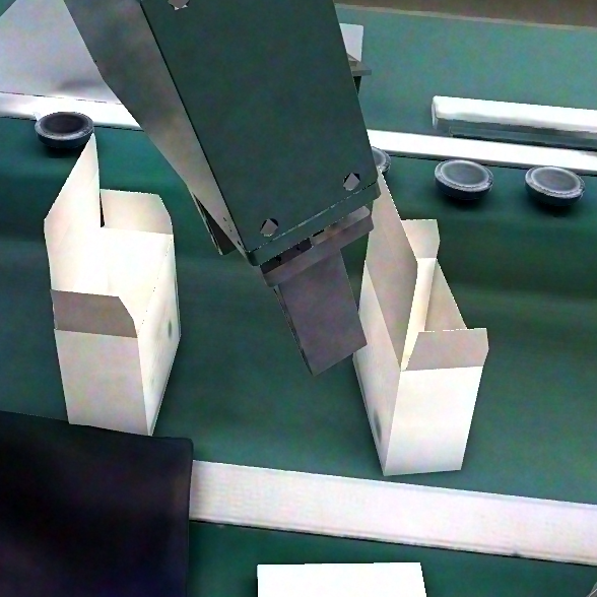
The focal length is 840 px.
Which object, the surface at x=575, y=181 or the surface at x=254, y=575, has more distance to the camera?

surface at x=575, y=181

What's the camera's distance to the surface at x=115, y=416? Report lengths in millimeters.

520

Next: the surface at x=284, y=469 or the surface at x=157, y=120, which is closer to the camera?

surface at x=157, y=120

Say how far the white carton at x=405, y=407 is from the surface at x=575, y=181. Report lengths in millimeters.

381

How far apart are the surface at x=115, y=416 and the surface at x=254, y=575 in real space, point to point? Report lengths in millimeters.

130

